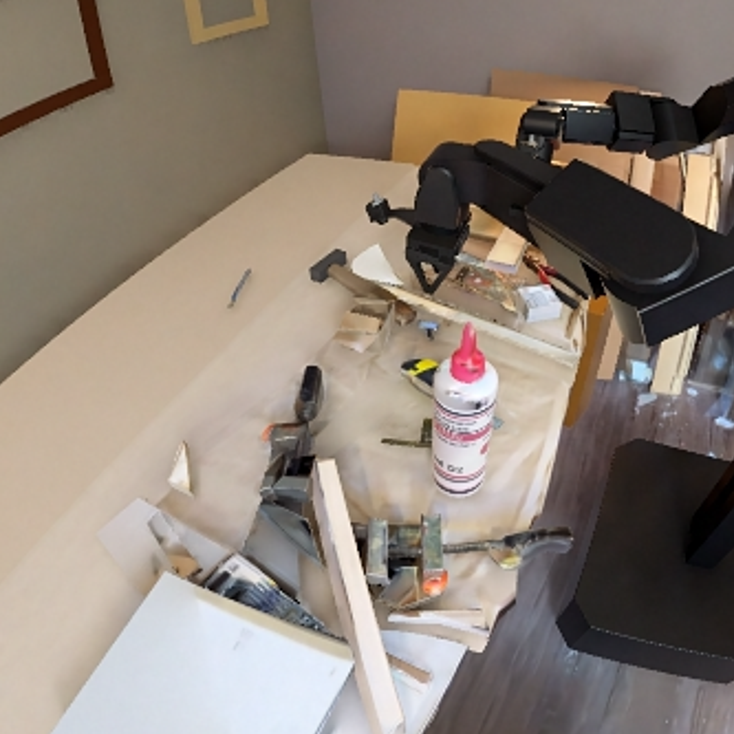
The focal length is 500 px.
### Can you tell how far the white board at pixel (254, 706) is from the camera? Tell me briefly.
Somewhere near 37.3cm.

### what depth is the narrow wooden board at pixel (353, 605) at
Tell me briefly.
The narrow wooden board at pixel (353, 605) sits about 43.0cm away.

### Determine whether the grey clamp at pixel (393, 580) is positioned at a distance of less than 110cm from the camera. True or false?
true

